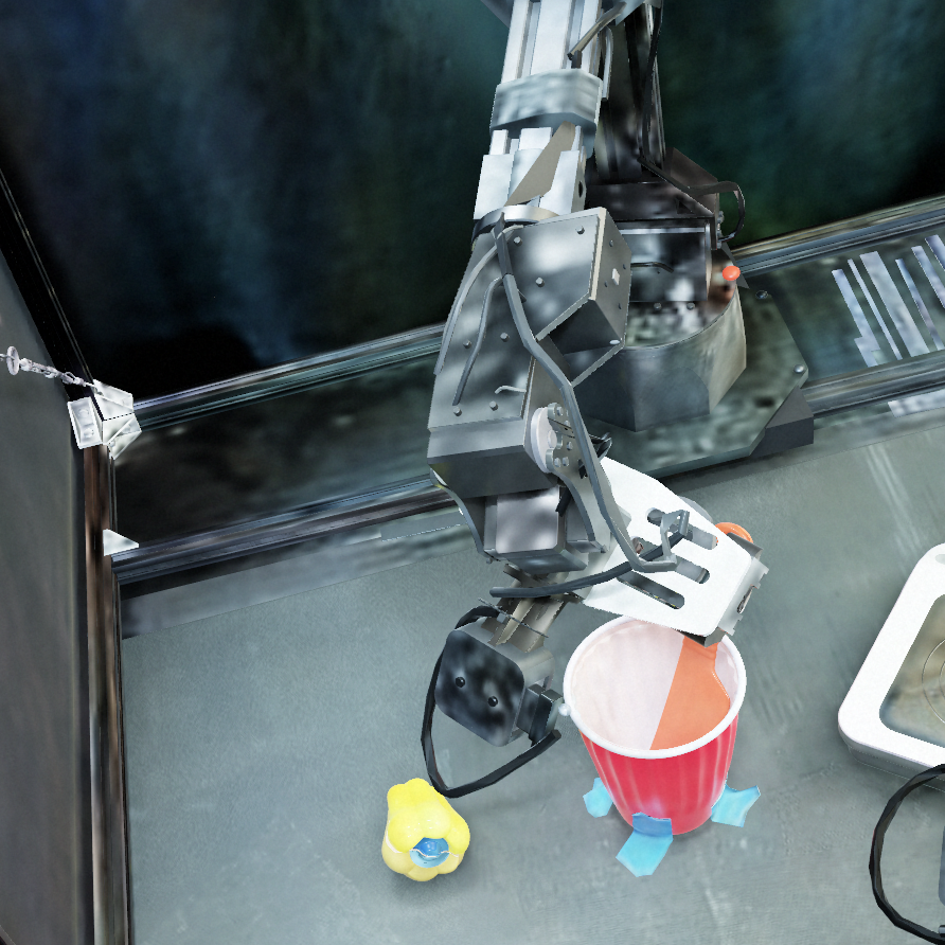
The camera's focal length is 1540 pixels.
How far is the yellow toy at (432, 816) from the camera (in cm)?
94.6
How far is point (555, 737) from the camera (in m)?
0.699
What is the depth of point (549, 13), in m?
0.704
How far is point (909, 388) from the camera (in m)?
1.098
